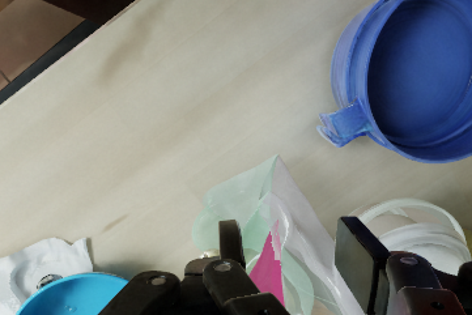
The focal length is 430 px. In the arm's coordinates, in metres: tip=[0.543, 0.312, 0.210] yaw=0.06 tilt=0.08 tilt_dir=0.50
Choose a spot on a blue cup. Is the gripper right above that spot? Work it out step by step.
Blue cup: at (466, 68)
Spot straight below the gripper: (229, 154)
Gap right in the image ≈ 0.162 m
Gap up in the image ≈ 0.061 m
Image right, in the arm's axes = (cos(yaw), sin(yaw)) = (cos(0.06), sin(0.06)) = (0.998, 0.060)
Image up, in the arm's axes = (-sin(yaw), cos(yaw)) = (-0.060, 0.998)
Move = gap right × image right + gap up × image up = 0.162 × (0.998, 0.060) + 0.061 × (-0.060, 0.998) = (0.158, 0.071) m
Target = tip + move = (0.543, 0.312) + (0.158, 0.071) = (0.701, 0.383) m
Length of the move = √(0.158² + 0.071²) = 0.173 m
Lined up (within 0.02 m)? 0.173 ≥ 0.02, so no
